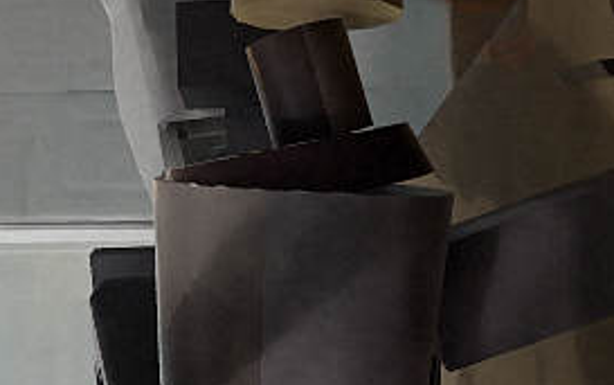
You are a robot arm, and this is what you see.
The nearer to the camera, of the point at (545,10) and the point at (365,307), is the point at (365,307).
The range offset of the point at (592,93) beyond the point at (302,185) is 12.8cm.
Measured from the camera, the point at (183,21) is 15.4cm away.
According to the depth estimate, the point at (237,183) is 8.0cm from the camera.
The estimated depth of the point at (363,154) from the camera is 8.2cm.
